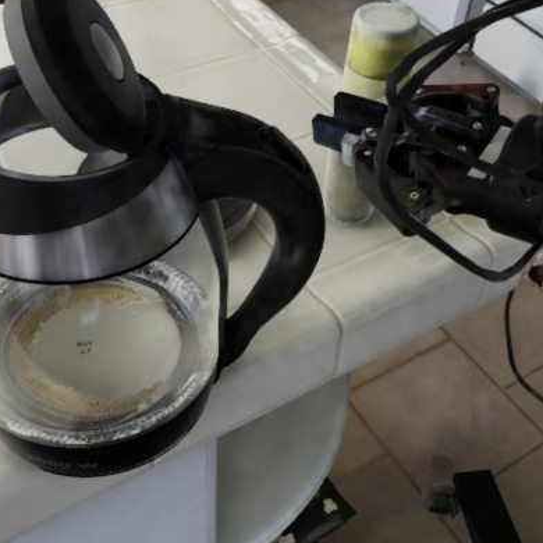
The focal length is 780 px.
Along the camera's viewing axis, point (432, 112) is 48.7 centimeters out.
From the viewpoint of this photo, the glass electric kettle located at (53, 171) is 49.7 centimeters away.
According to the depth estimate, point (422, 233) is 36.0 centimeters from the camera.
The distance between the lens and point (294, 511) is 82.4 centimeters.
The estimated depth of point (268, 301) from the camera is 48.2 centimeters.
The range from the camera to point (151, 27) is 86.0 centimeters.
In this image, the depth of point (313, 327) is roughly 56.9 centimeters.
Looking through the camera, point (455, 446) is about 158.7 centimeters away.
